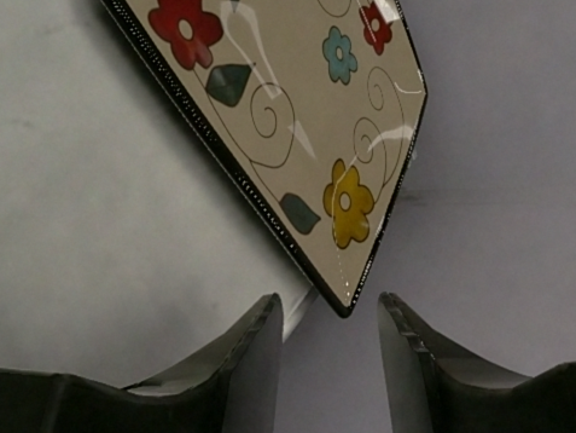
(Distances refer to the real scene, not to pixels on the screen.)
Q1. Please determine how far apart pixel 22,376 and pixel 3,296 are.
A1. approximately 11.0 centimetres

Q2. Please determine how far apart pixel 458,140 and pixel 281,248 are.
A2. approximately 26.0 centimetres

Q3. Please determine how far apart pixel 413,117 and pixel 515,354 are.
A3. approximately 18.7 centimetres

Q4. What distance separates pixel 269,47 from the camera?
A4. approximately 21.7 centimetres

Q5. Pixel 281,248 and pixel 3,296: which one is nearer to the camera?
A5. pixel 3,296

